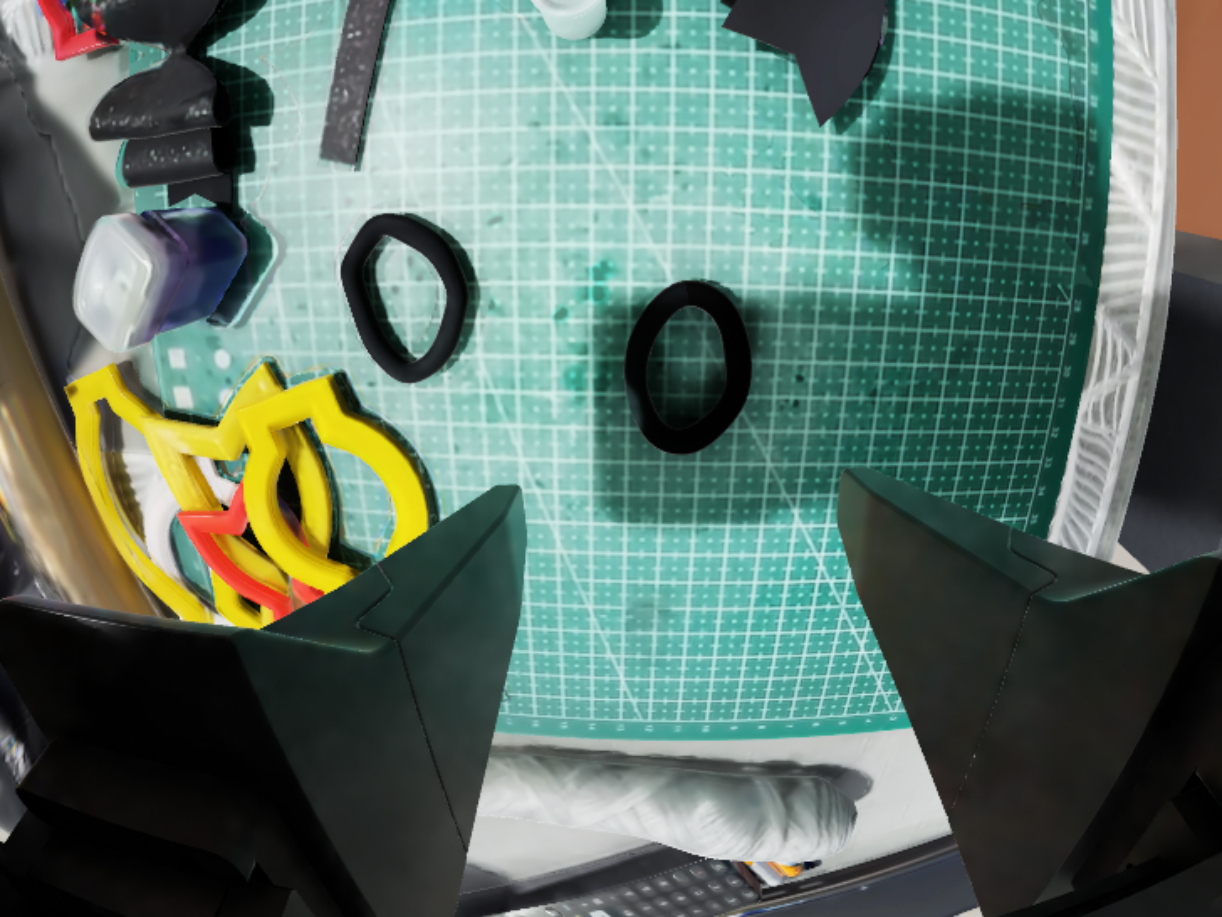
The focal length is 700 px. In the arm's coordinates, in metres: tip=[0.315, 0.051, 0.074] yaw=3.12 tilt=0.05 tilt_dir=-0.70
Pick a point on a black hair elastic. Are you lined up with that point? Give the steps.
Black hair elastic: at (741, 350)
Where the gripper would land: (668, 369)
Error right in the image ≈ 0.018 m
Error up in the image ≈ 0.006 m
Image right, in the arm's axes = (cos(yaw), sin(yaw)) = (cos(3.12), sin(3.12)) = (-1.000, 0.022)
Image up, in the arm's axes = (-sin(yaw), cos(yaw)) = (-0.022, -1.000)
Move = error right · image right + error up · image up = 0.018 · (-1.000, 0.022) + 0.006 · (-0.022, -1.000) = (-0.018, -0.006) m
Goal = tip + move = (0.315, 0.051) + (-0.018, -0.006) = (0.297, 0.045) m
Distance to move = √((-0.018)² + (-0.006)²) = 0.019 m
Lined up (within 0.02 m)? 0.019 < 0.02, so yes
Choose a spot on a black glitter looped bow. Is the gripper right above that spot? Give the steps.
Black glitter looped bow: at (168, 106)
Where the gripper would land: (668, 369)
Error right in the image ≈ -0.129 m
Error up in the image ≈ 0.083 m
Image right, in the arm's axes = (cos(yaw), sin(yaw)) = (cos(3.12), sin(3.12)) = (-1.000, 0.022)
Image up, in the arm's axes = (-sin(yaw), cos(yaw)) = (-0.022, -1.000)
Move = error right · image right + error up · image up = -0.129 · (-1.000, 0.022) + 0.083 · (-0.022, -1.000) = (0.127, -0.086) m
Goal = tip + move = (0.315, 0.051) + (0.127, -0.086) = (0.442, -0.035) m
Distance to move = √(0.127² + (-0.086)²) = 0.153 m
Lined up (within 0.02 m)? 0.153 ≥ 0.02, so no
